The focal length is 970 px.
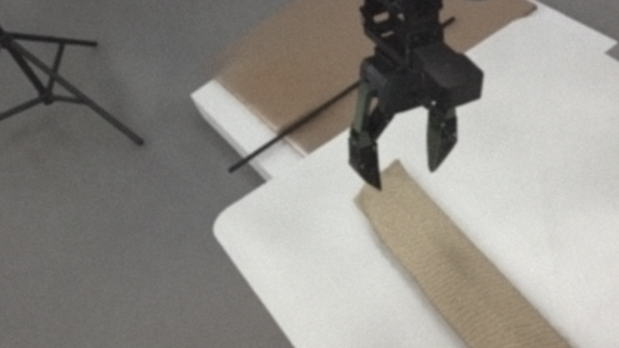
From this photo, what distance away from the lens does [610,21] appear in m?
2.60

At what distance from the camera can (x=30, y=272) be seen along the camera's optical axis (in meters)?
2.76

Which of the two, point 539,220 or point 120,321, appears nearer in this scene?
point 539,220

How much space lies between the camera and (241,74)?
285.0cm

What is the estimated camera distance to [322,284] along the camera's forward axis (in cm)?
124.0

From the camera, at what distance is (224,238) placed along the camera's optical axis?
1365 millimetres

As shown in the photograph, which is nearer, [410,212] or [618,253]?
[618,253]

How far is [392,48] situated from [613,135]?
387 millimetres

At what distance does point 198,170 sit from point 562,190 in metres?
1.71

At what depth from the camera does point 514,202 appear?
4.025ft

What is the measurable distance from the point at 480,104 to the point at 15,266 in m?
1.83

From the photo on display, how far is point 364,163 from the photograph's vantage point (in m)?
1.09

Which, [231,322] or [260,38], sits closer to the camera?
[231,322]

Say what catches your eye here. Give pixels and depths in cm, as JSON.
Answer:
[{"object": "white rectangular slab", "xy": [240, 135], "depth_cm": 268.0}, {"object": "light stand", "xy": [84, 98], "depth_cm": 297.5}, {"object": "long brown towel strip", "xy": [430, 240], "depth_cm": 119.4}]

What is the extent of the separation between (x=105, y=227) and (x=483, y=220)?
1748 millimetres

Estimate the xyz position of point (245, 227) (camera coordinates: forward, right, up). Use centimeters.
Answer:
(136.6, -9.0, -7.5)

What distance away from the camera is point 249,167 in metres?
2.73

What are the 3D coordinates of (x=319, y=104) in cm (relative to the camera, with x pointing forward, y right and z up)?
(261.9, 2.7, 18.7)
